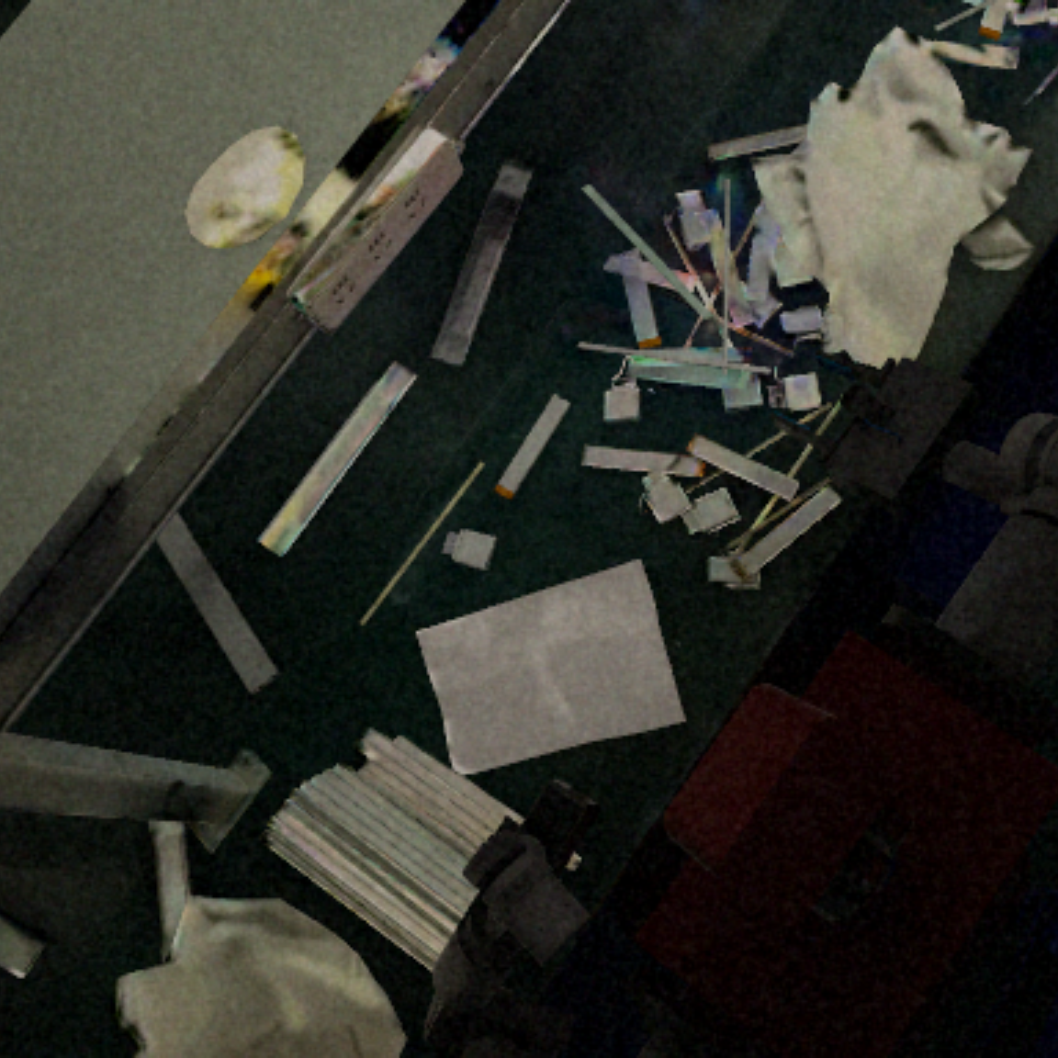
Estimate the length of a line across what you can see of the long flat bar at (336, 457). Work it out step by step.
Actual size ≈ 27.7 cm
Endpoints: (269, 548), (405, 366)
Size in pixels = √((405 - 269)² + (548 - 366)²) = 227 px
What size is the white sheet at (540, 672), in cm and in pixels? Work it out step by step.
Actual size ≈ 26.8 cm
Endpoints: (438, 700), (663, 639)
Size in pixels = √((663 - 438)² + (700 - 639)²) = 233 px
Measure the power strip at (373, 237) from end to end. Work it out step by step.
Actual size ≈ 19.5 cm
Endpoints: (307, 319), (455, 138)
Size in pixels = √((455 - 307)² + (319 - 138)²) = 234 px
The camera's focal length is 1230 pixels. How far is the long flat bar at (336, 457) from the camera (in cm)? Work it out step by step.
Distance = focal length · actual size / size in pixels = 1230 · 27.7 / 227 = 150.1 cm
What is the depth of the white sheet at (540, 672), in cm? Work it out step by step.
Distance = focal length · actual size / size in pixels = 1230 · 26.8 / 233 = 141.5 cm
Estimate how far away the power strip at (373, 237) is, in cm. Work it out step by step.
Distance = focal length · actual size / size in pixels = 1230 · 19.5 / 234 = 102.5 cm
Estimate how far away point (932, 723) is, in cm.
84.1
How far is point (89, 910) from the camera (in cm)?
143.0
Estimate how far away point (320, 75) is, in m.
1.033
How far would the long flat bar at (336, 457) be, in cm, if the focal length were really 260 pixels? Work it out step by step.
Distance = focal length · actual size / size in pixels = 260 · 27.7 / 227 = 31.7 cm
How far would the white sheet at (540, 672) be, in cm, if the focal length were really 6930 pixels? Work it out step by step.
Distance = focal length · actual size / size in pixels = 6930 · 26.8 / 233 = 797.1 cm
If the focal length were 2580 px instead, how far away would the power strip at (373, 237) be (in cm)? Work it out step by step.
Distance = focal length · actual size / size in pixels = 2580 · 19.5 / 234 = 215.0 cm
